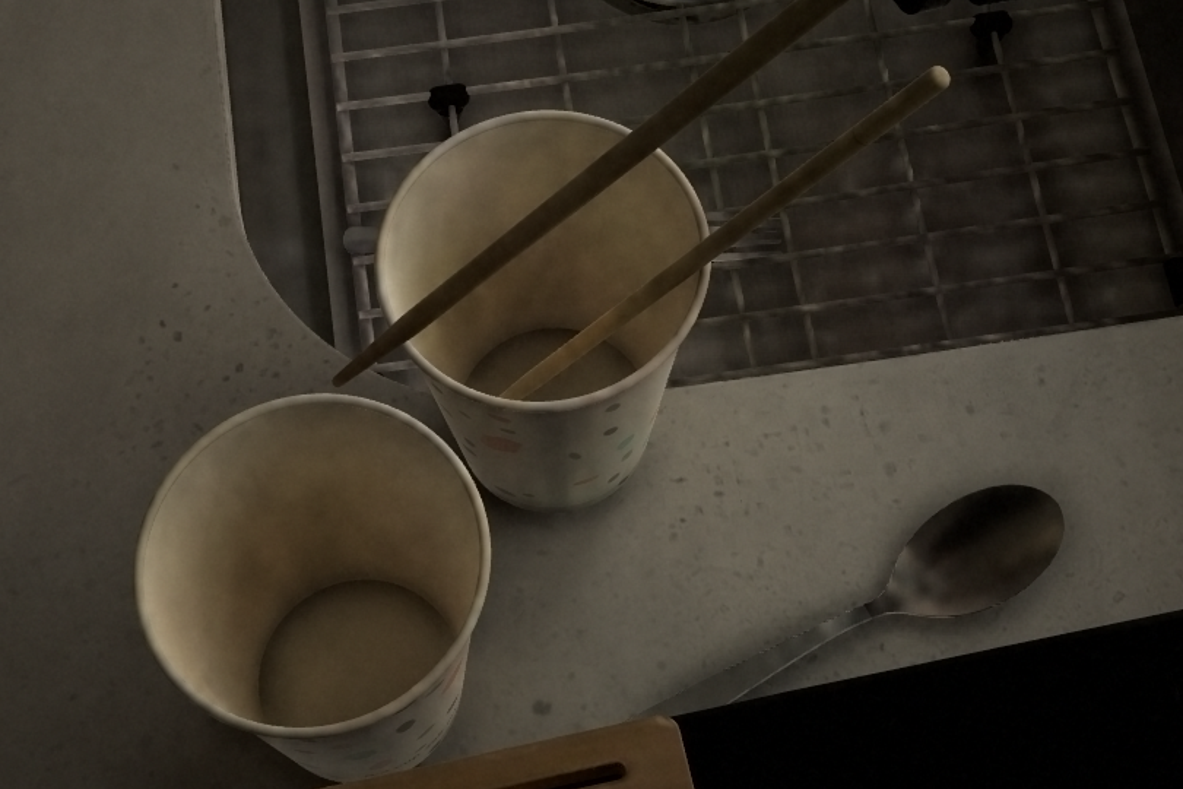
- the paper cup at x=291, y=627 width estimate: 8.7 centimetres
